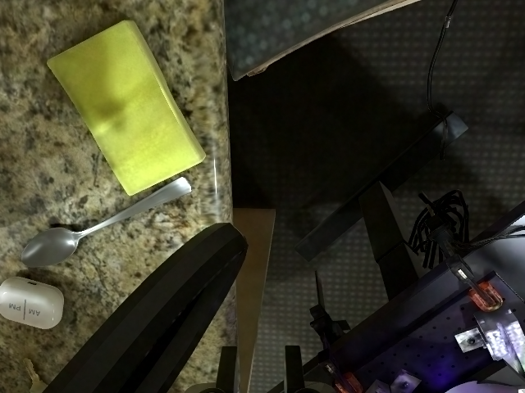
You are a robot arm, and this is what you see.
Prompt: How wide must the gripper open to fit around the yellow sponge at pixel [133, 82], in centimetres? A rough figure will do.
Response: 7 cm

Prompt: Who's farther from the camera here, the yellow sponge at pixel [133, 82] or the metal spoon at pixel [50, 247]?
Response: the metal spoon

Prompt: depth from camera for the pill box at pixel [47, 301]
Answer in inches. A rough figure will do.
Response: 16 in

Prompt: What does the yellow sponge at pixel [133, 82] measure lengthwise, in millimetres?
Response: 116 mm

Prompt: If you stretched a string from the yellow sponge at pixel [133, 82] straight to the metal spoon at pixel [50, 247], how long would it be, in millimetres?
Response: 181 mm

